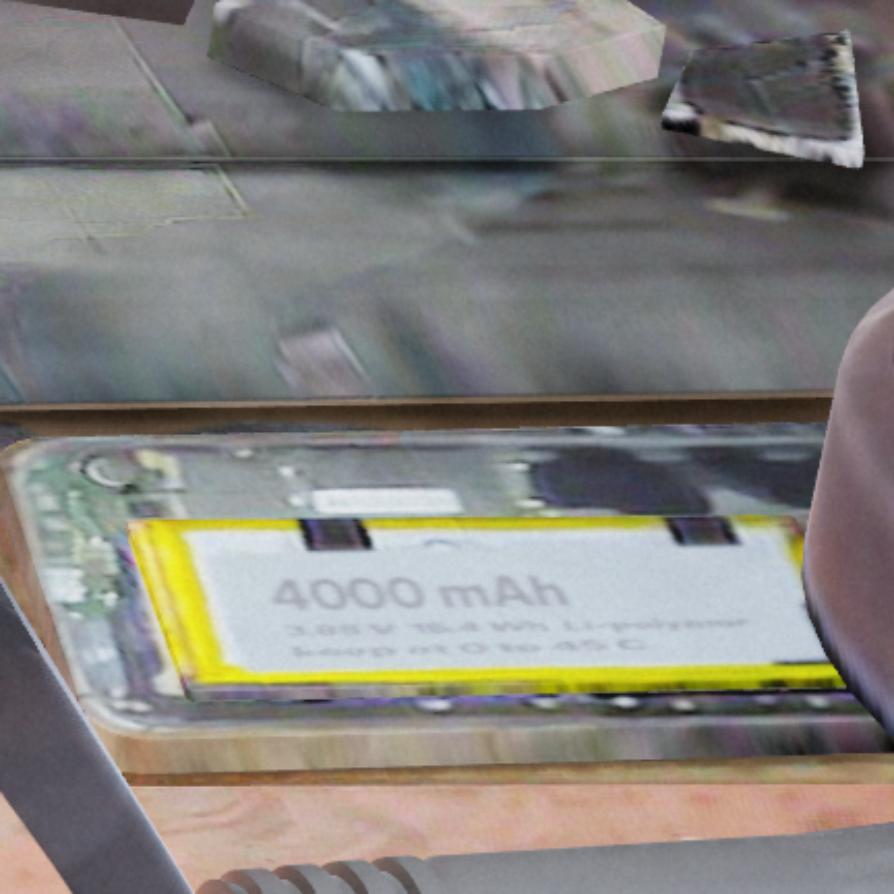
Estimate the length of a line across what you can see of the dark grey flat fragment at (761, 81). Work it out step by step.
Actual span ~ 2.7 cm
Edge pixels: (683, 66), (858, 101)
Apparent span = sqrt((858 - 683)**2 + (101 - 66)**2) = 178 px
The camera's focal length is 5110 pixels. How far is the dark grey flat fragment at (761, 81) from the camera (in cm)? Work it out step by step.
Distance from the camera = focal length * actual span / apparent span = 5110 * 2.7 / 178 = 77.5 cm
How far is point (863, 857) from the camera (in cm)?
59.4
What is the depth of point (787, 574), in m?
0.701
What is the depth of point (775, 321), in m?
0.753
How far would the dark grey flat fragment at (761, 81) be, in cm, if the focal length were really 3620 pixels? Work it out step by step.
Distance from the camera = focal length * actual span / apparent span = 3620 * 2.7 / 178 = 54.9 cm
